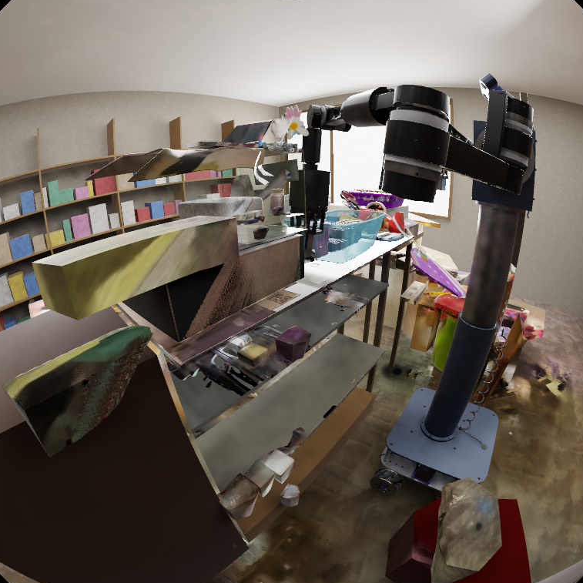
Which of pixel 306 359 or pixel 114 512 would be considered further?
pixel 306 359

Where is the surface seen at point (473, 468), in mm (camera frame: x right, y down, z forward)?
(746, 727, 817)

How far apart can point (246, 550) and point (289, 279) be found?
1119 mm

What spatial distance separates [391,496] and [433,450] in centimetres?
31.7

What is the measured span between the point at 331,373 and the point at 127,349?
105.7 centimetres

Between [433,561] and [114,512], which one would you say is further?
[433,561]

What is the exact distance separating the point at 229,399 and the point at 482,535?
2.537 ft

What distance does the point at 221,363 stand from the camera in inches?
29.24

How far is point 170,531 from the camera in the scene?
1.519ft

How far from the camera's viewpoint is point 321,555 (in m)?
0.771

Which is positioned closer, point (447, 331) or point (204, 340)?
point (204, 340)

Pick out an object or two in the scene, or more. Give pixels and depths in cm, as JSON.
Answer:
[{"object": "small dark purple block", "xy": [294, 337], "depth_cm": 73.9}, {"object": "yellow-green box", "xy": [75, 290], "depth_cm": 25.3}, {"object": "dark green wedge", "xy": [71, 394], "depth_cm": 21.9}, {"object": "translucent blue plastic container", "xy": [332, 239], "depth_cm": 71.1}]

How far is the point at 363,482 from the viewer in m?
1.102

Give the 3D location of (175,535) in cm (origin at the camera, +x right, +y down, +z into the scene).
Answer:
(-29.6, 62.3, 47.9)

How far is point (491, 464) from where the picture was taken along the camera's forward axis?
1026 millimetres

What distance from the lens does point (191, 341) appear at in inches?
16.38

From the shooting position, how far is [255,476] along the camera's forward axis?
2.233ft

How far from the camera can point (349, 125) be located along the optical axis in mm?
592
